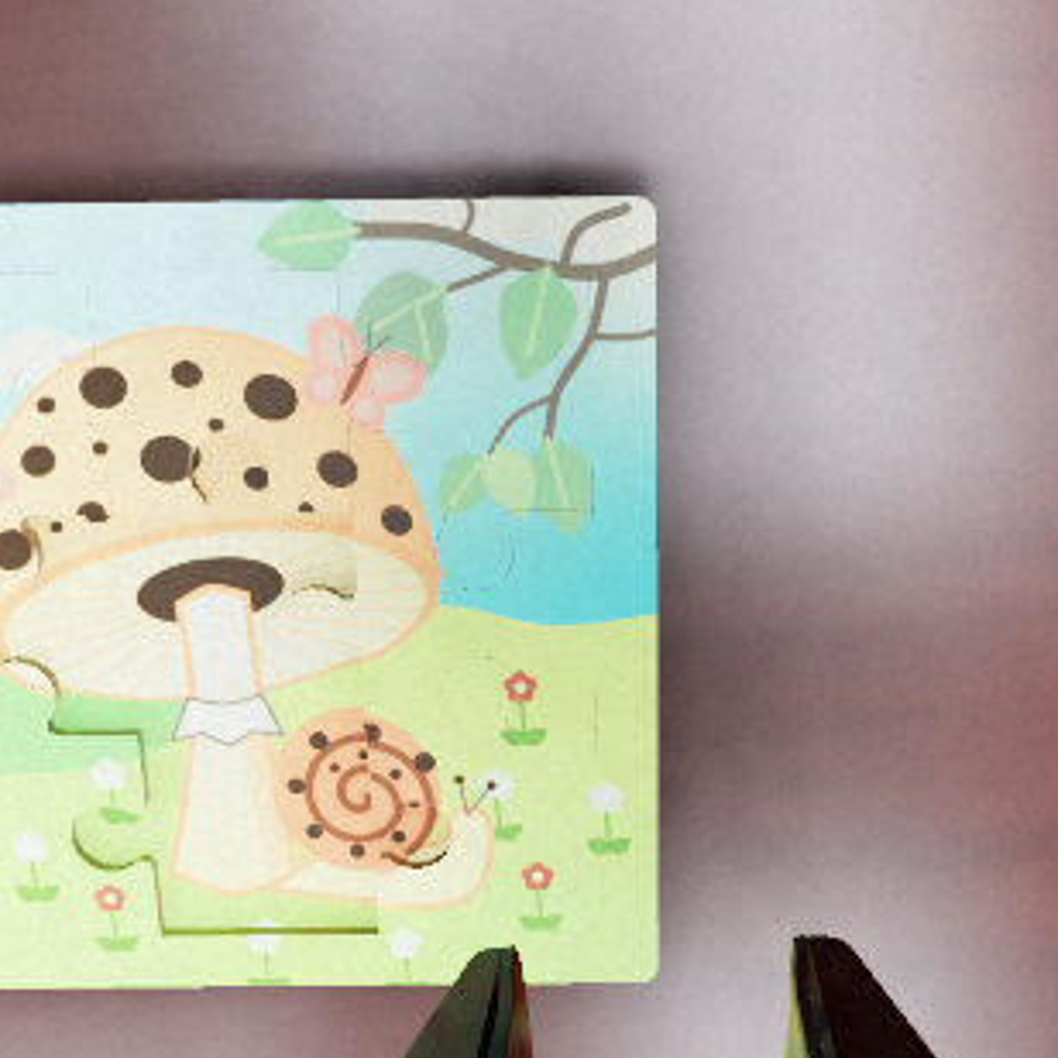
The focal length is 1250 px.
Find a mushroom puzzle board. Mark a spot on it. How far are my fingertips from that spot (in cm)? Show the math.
Where the fingertips would meet: pixel (650, 1019), depth ≈ 9.4 cm
Mushroom puzzle board: pixel (276, 857), depth ≈ 23.2 cm
Forward = object depth - fingertip depth = 23.2 - 9.4 = 13.8 cm
Right of the fingertips ≈ -6.4 cm
Down from the fingertips ≈ 3.0 cm
Total distance = √(forward² + right² + down²) = √(13.8² + (-6.4)² + 3.0²) = 15.5 cm
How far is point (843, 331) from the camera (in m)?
0.211
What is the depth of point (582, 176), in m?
0.204
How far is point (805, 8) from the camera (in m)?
0.198
